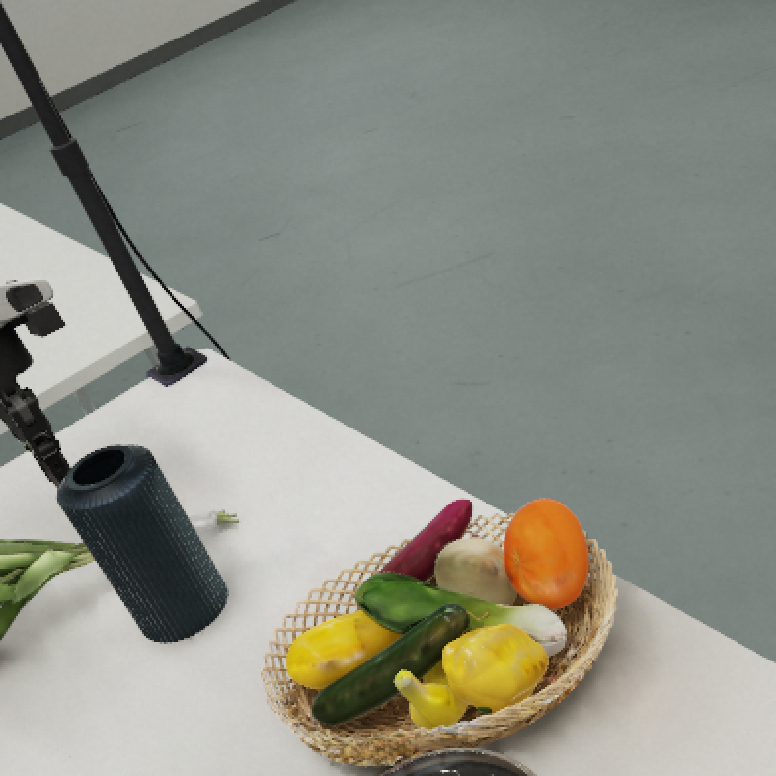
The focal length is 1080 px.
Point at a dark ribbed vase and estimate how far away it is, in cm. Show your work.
Position in the image: (113, 484)
Opposite edges: (89, 454), (203, 629)
Apparent span = √((203 - 89)² + (629 - 454)²) = 209 px
Real span ≈ 20.6 cm
Distance from the camera = focal length · real span / apparent span = 1080 · 20.6 / 209 = 106.4 cm
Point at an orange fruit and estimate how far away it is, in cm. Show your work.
Position in the image: (540, 571)
Opposite edges: (504, 554), (587, 554)
Apparent span = 587 - 504 = 83 px
Real span ≈ 7.4 cm
Distance from the camera = focal length · real span / apparent span = 1080 · 7.4 / 83 = 96.3 cm
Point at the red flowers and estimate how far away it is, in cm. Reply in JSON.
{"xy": [10, 585], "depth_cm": 107.7}
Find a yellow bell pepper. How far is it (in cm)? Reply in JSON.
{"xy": [504, 654], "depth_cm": 85.3}
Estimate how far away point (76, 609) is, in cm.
117.9
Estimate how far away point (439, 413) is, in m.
2.678
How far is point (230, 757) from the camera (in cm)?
95.7
